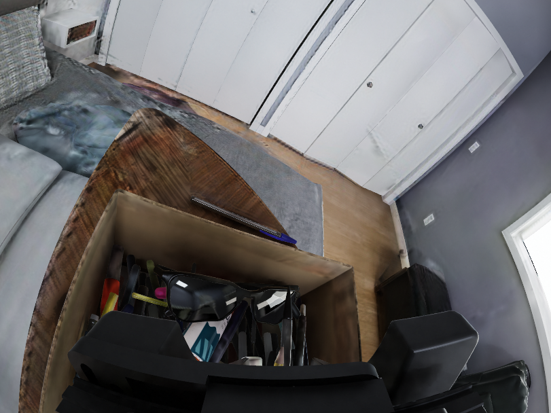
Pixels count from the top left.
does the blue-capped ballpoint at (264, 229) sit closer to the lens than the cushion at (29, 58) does yes
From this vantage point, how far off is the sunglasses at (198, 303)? around 166 mm
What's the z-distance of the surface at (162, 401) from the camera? around 38 mm
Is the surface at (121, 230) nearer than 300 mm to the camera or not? yes
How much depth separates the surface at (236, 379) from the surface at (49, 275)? around 131 mm
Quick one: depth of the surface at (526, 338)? around 869 mm
